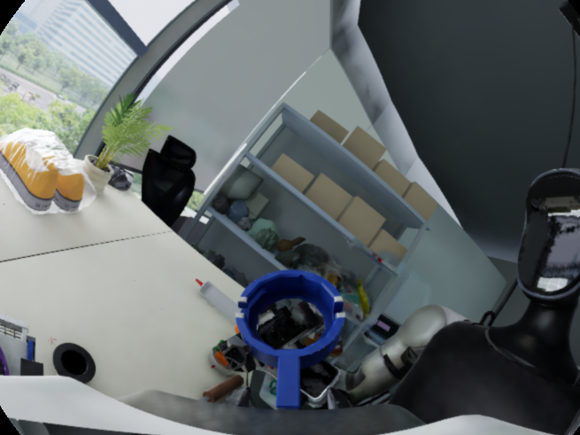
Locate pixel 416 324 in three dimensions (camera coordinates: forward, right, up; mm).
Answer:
(266, 166, -141)

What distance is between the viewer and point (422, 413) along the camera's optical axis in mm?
140

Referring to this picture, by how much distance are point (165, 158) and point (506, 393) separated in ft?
4.862

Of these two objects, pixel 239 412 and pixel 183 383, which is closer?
pixel 239 412

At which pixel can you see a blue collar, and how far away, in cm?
(320, 290), 16.5 cm

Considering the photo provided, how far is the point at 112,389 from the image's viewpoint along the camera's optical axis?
6.76 inches

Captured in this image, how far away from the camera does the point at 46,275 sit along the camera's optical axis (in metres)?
0.214

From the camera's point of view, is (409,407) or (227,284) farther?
(227,284)

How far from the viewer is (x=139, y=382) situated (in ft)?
0.692

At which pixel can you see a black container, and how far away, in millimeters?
(74, 367), 153 millimeters

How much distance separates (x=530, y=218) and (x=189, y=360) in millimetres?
497

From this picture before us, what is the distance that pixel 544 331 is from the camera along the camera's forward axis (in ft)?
0.363

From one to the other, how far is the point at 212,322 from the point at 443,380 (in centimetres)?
43.5

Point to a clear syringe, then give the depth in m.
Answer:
(206, 289), 0.514 m

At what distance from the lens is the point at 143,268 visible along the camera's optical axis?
0.439m

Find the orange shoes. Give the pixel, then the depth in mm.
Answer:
[58,185], 305 mm

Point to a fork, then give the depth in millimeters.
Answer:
(212, 395), 254 millimeters

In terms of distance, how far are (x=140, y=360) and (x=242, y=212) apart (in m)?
1.455

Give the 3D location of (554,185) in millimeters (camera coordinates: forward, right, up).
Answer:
(126, 250, 32)

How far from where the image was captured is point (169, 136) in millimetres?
1167

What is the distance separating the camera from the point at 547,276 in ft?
0.380

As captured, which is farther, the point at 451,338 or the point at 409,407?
the point at 451,338

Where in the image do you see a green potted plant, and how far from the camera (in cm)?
[98,169], 48.5 cm
